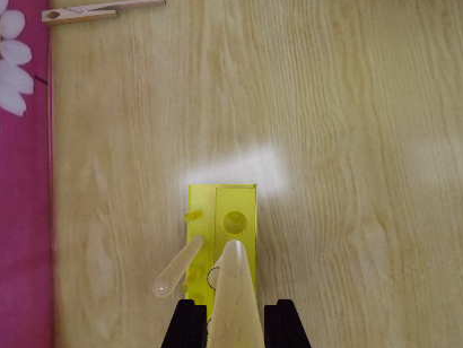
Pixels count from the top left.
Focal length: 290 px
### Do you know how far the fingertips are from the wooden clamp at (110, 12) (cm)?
Approximately 41.8 centimeters.

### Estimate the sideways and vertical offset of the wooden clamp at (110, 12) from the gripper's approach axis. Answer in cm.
Left 16.7 centimeters; up 18.1 centimeters.

